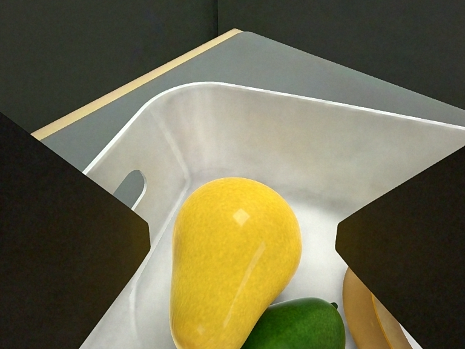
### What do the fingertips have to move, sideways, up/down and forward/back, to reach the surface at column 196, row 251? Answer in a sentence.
It's 0.8 in left, 0.5 in down and 0.3 in forward.

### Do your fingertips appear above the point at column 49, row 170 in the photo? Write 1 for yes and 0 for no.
0.

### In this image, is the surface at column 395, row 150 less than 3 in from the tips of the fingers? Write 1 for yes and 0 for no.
0

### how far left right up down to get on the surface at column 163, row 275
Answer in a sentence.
The offset is 2.1 in left and 2.5 in down.

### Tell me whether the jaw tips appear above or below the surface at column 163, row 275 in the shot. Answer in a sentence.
The jaw tips appear above the surface at column 163, row 275 in the shot.

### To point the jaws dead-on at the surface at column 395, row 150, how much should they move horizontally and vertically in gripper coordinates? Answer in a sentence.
The in-plane displacement from the gripper axis to the surface at column 395, row 150 amounts to 3.8 in right and 1.1 in up.

